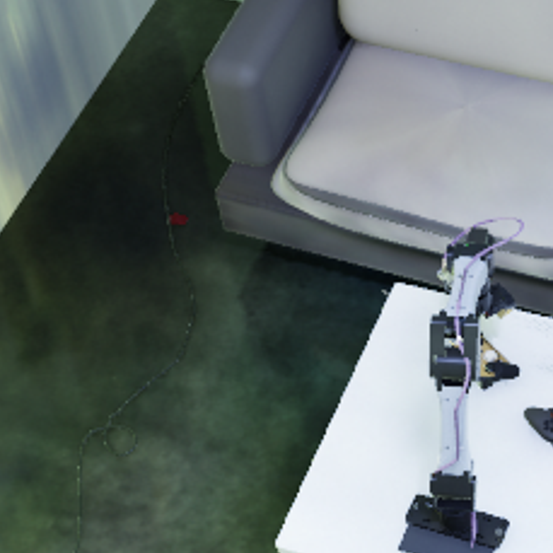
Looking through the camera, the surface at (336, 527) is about 13.2 ft away.
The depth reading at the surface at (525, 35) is 15.4 ft.
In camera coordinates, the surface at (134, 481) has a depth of 15.6 ft.
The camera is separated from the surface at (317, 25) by 16.3 ft.
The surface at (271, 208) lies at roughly 16.0 ft from the camera.
